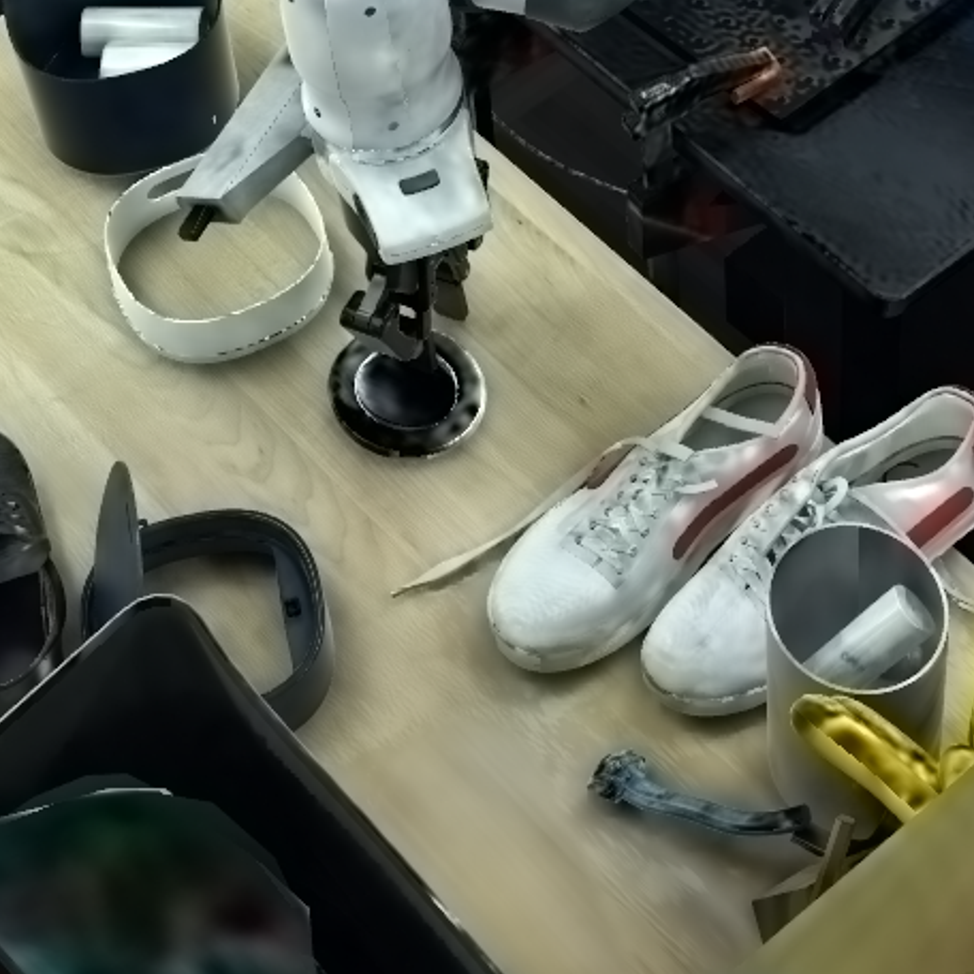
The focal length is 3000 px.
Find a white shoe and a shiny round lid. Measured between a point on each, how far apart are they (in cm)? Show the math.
White shoe: pixel (543, 620), depth: about 163.1 cm
Shiny round lid: pixel (430, 400), depth: about 177.3 cm
Offset across the image: about 12.8 cm
Depth offset = 177.3 - 163.1 = 14.2 cm
Total distance = sqrt(offset across the image^2 + depth offset^2) = sqrt(12.8^2 + 14.2^2) = 19.1 cm
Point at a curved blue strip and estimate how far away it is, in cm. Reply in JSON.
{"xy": [618, 774], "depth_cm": 158.7}
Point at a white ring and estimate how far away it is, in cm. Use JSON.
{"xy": [223, 340], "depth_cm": 179.4}
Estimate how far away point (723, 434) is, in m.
1.731
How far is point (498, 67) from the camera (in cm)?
211.3
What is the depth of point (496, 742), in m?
1.628
